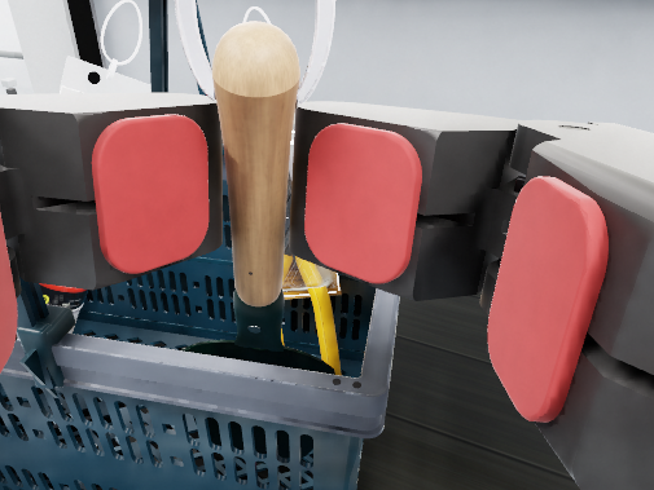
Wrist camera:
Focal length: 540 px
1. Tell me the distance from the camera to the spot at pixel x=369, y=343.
18.7 centimeters
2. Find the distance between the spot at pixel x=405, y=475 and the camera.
32.1 centimeters
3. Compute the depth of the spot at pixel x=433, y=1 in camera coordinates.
41.2 centimeters
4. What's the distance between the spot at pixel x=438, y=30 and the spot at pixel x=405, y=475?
31.4 centimeters
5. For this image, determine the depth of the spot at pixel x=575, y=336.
7.2 centimeters
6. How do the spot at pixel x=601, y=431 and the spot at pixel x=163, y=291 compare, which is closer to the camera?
The spot at pixel x=601, y=431
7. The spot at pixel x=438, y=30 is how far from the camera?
41.9 centimeters
